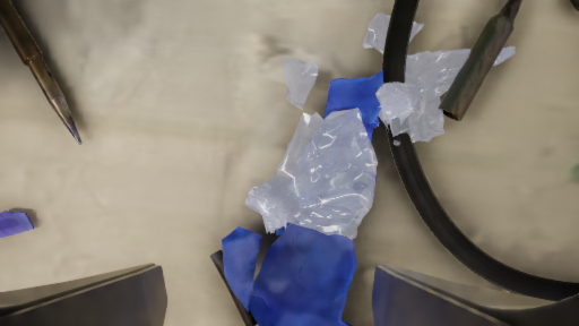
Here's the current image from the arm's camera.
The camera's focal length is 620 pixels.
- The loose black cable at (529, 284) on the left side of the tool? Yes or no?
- no
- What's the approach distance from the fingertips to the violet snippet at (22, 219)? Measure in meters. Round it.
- roughly 0.03 meters
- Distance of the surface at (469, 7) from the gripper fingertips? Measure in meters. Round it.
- roughly 0.09 meters
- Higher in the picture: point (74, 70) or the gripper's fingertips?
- point (74, 70)
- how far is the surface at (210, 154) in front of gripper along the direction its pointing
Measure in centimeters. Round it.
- roughly 4 centimeters
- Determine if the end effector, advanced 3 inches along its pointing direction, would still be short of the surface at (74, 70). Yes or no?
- no
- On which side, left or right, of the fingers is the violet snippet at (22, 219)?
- left
